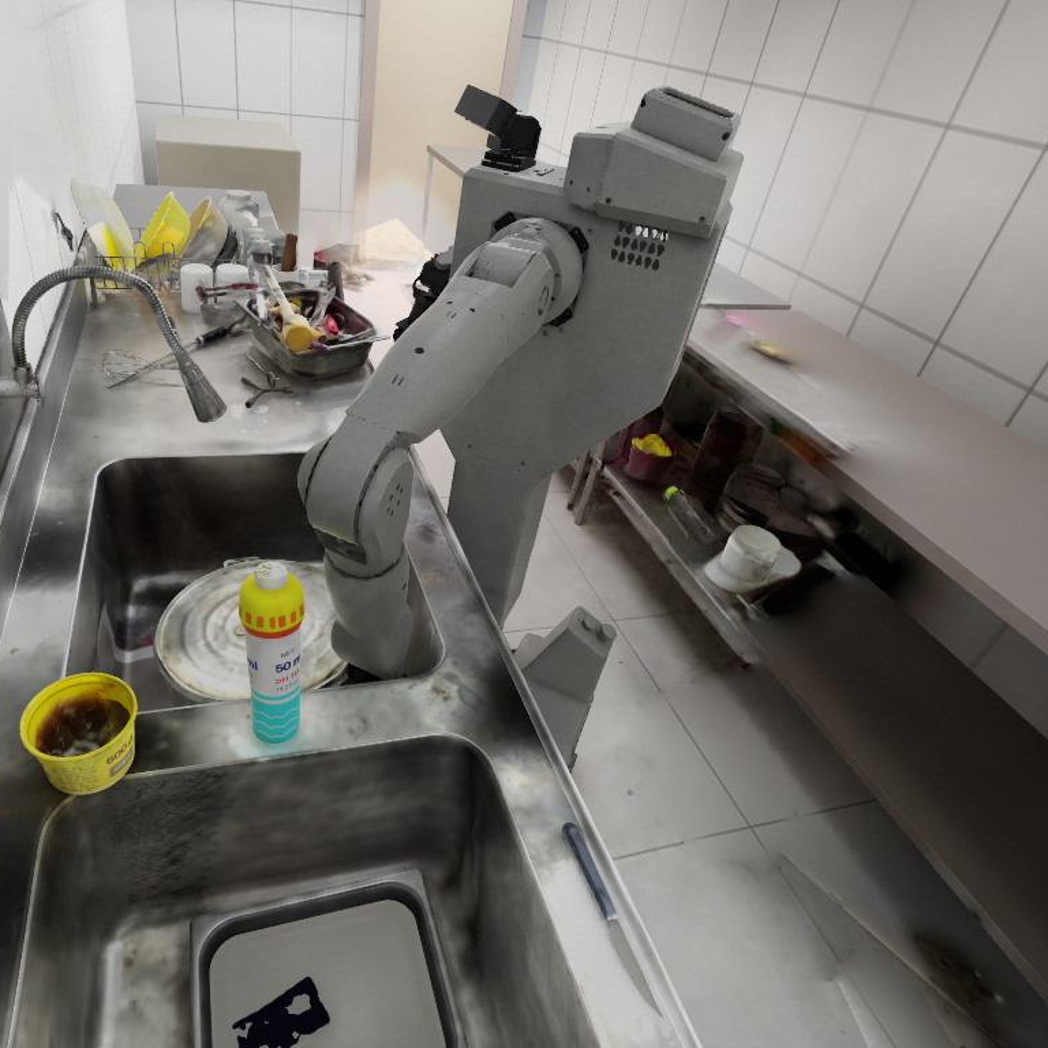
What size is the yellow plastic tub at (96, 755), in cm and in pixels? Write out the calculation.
True size ≈ 13.6 cm
Edges: (53, 682), (121, 777)
Apparent size = √((121 − 53)² + (777 − 682)²) = 117 px
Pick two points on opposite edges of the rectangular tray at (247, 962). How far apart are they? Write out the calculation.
True size ≈ 33.4 cm
Edges: (189, 957), (445, 957)
Apparent size = 445 − 189 = 256 px
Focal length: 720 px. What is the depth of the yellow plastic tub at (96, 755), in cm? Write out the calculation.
Distance = focal length × true size ÷ apparent size = 720 × 13.6 ÷ 117 = 83.7 cm
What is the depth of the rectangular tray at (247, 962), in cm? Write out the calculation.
Distance = focal length × true size ÷ apparent size = 720 × 33.4 ÷ 256 = 93.9 cm
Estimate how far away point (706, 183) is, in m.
0.924
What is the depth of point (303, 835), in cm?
101.3
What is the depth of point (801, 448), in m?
1.784
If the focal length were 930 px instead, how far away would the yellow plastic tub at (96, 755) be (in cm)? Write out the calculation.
Distance = focal length × true size ÷ apparent size = 930 × 13.6 ÷ 117 = 108.1 cm
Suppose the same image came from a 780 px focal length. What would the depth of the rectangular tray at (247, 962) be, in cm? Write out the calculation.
Distance = focal length × true size ÷ apparent size = 780 × 33.4 ÷ 256 = 101.8 cm
